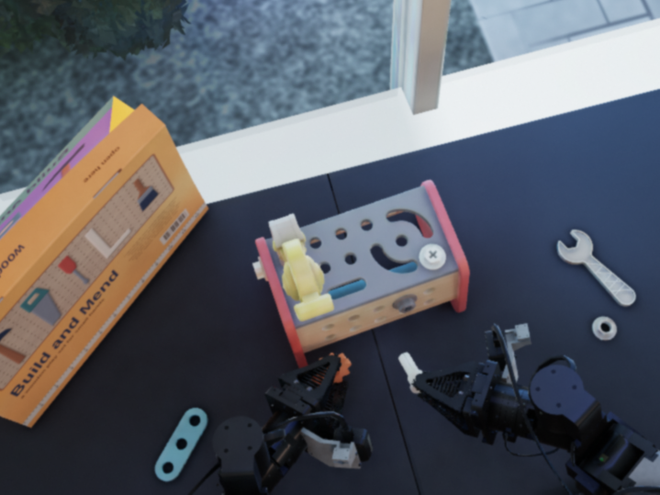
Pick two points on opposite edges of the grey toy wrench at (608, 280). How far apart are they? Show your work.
Real size ≈ 11.1 cm
Endpoints: (574, 247), (631, 303)
Apparent size = √((631 − 574)² + (303 − 247)²) = 80 px
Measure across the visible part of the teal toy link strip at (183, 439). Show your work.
Real size ≈ 10.3 cm
Endpoints: (161, 479), (201, 409)
Apparent size = √((201 − 161)² + (479 − 409)²) = 81 px
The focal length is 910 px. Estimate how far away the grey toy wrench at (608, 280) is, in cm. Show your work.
Depth = focal length × real size / apparent size = 910 × 11.1 / 80 = 126.3 cm
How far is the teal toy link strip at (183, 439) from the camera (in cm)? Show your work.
Depth = focal length × real size / apparent size = 910 × 10.3 / 81 = 115.7 cm
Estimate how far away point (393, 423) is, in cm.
123.6
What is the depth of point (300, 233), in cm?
108.0
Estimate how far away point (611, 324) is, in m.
1.268
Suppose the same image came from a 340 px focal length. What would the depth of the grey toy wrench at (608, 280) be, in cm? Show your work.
Depth = focal length × real size / apparent size = 340 × 11.1 / 80 = 47.2 cm
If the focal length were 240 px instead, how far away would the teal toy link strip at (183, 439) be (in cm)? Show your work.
Depth = focal length × real size / apparent size = 240 × 10.3 / 81 = 30.5 cm
